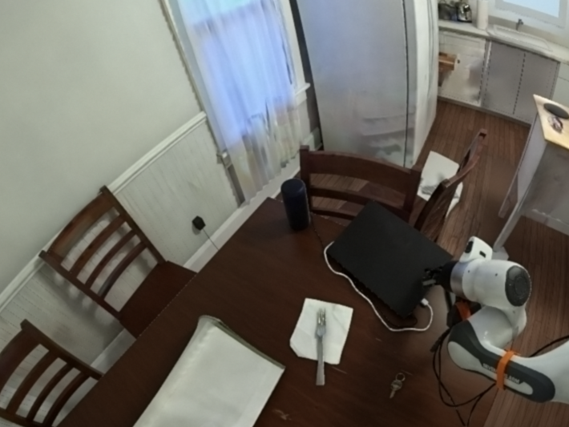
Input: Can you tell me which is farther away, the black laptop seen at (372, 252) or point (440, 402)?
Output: black laptop seen at (372, 252)
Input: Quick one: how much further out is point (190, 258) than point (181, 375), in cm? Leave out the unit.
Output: 121.4
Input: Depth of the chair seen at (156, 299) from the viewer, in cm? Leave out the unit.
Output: 128.3
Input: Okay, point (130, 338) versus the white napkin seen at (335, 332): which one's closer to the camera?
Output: white napkin seen at (335, 332)
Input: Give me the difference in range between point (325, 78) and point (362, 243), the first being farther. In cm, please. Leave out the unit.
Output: 108.8
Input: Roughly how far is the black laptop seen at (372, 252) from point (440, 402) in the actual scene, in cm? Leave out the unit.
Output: 47.2
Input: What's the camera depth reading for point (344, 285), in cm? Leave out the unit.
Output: 85.9
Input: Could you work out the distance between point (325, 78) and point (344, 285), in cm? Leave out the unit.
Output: 162.5
